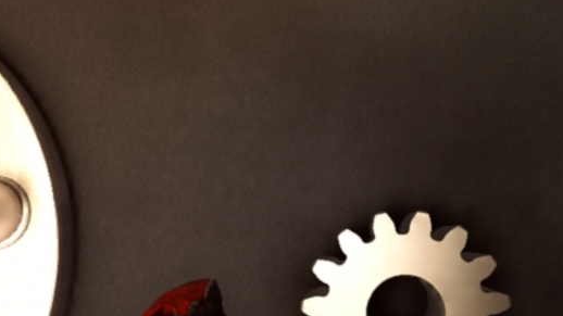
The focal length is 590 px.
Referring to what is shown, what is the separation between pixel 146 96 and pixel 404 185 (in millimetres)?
69

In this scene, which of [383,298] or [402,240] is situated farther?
[383,298]

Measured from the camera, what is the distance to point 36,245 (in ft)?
0.47

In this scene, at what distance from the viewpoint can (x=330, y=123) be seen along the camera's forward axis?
14.8 cm

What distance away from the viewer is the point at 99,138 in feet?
0.51

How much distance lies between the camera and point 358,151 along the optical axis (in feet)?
0.48

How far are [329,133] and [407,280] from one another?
41 millimetres

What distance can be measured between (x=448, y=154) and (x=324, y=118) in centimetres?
3.2

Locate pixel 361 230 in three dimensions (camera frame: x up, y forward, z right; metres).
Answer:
(-0.018, 0.143, 0.020)

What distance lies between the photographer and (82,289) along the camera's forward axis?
15.0 centimetres

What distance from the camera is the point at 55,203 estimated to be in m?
0.14

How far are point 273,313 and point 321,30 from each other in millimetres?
72

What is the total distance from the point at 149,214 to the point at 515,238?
9.0cm

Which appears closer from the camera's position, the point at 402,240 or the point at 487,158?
the point at 402,240

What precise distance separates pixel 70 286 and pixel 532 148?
4.69 inches

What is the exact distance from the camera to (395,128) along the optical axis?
146 mm

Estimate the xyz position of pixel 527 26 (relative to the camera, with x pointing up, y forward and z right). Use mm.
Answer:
(33, 145, 61)

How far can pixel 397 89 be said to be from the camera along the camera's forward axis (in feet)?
0.48

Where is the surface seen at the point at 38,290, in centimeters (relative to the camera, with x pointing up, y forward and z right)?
(-3.1, 14.3, -5.7)

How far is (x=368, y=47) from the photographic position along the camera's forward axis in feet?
0.49

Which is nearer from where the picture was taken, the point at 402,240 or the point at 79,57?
the point at 402,240
